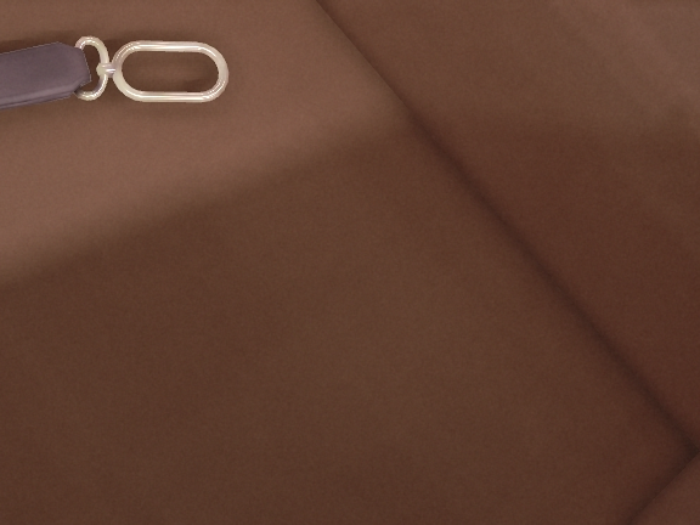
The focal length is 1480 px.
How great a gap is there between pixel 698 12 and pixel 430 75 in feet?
0.552

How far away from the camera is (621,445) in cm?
59.3

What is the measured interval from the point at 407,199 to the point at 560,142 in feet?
0.296

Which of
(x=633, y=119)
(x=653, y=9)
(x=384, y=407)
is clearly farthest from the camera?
(x=384, y=407)

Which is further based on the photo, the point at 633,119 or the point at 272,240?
the point at 272,240

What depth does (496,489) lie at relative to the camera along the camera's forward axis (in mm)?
578

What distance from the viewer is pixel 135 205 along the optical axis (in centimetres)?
56.8

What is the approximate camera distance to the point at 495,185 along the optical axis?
23.08 inches

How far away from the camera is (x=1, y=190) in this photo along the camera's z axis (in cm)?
55.8

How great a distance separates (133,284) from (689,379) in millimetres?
216

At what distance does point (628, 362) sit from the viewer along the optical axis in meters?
0.598

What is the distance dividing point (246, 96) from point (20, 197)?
0.319 feet

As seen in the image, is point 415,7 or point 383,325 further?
point 383,325

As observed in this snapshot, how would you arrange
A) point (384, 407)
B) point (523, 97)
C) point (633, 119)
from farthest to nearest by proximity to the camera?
point (384, 407)
point (523, 97)
point (633, 119)

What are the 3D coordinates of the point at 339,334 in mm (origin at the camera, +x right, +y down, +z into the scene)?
(-4, 28, 576)

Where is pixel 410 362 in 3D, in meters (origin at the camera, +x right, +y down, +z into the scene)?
(0.024, 0.039, 0.580)

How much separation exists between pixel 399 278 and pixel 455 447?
0.070m

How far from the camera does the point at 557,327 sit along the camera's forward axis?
0.598 metres

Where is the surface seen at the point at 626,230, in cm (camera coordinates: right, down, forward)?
(9.9, -1.2, 52.7)

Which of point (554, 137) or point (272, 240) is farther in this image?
point (272, 240)

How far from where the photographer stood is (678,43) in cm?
42.9

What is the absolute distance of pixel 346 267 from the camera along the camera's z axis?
1.911 ft
